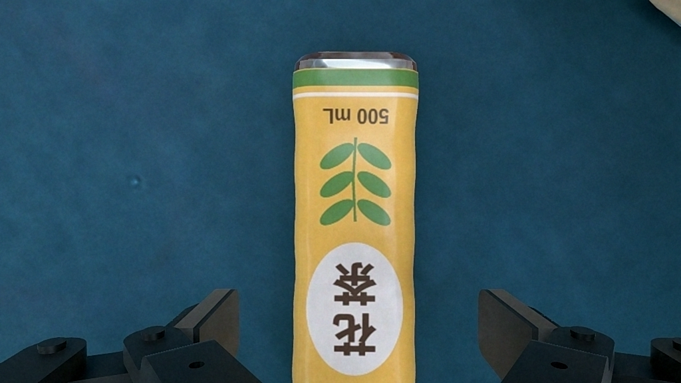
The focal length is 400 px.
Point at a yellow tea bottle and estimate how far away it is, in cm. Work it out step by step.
Position in the image: (349, 152)
Opposite edges: (295, 217), (414, 217)
Apparent size = 414 − 295 = 119 px
Actual size ≈ 5.2 cm
Distance from the camera = focal length × actual size ÷ apparent size = 400 × 5.2 ÷ 119 = 17.5 cm
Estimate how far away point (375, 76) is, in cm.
16.9
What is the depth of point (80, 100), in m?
0.23
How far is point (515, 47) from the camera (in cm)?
22.3
